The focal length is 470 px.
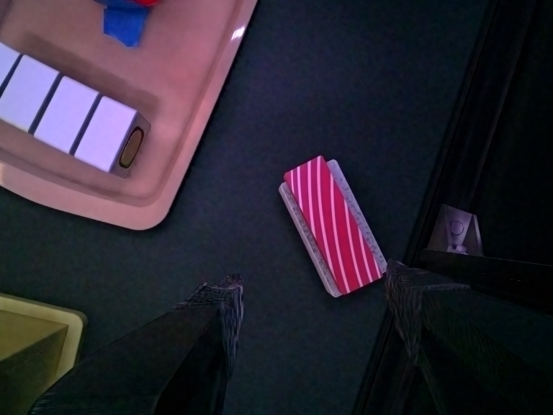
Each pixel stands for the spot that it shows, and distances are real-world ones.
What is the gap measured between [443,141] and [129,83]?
20.0 cm

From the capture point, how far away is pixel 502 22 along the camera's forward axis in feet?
0.931

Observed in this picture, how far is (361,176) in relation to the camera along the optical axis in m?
0.294

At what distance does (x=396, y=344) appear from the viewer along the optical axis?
0.272 m

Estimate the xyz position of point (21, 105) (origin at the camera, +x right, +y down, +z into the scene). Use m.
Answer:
(-0.134, -0.054, 0.246)

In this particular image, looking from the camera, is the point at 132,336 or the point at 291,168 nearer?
the point at 132,336

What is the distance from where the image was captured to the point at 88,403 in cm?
7.2

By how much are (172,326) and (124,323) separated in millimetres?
197

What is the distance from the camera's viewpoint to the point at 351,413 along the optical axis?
28.7 centimetres

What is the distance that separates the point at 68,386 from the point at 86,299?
0.222 meters

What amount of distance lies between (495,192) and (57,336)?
255 mm

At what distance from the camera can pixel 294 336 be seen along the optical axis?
11.31 inches

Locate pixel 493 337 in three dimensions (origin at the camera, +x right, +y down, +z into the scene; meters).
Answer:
(0.039, 0.024, 0.085)

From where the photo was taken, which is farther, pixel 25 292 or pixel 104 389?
pixel 25 292

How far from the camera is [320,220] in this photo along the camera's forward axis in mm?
257

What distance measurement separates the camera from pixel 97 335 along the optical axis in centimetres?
28.1

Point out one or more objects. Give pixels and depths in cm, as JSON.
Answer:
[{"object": "red striped slab", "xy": [347, 258], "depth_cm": 25.7}, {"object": "white sushi roll", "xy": [118, 140], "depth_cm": 24.8}]
